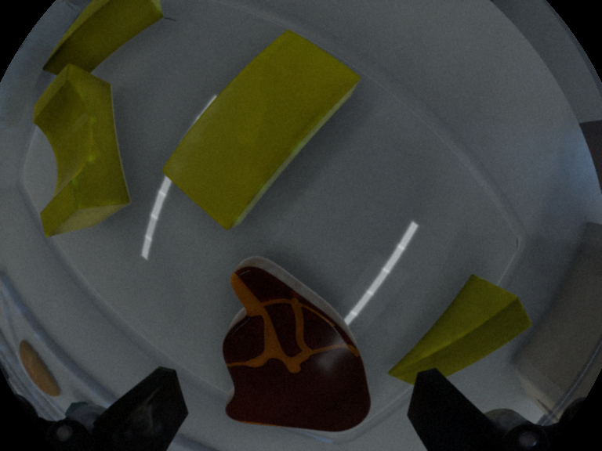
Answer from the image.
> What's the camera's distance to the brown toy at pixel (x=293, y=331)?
68 mm.
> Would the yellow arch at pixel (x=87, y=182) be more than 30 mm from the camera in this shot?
Yes.
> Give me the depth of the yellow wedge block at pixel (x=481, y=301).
66 mm.
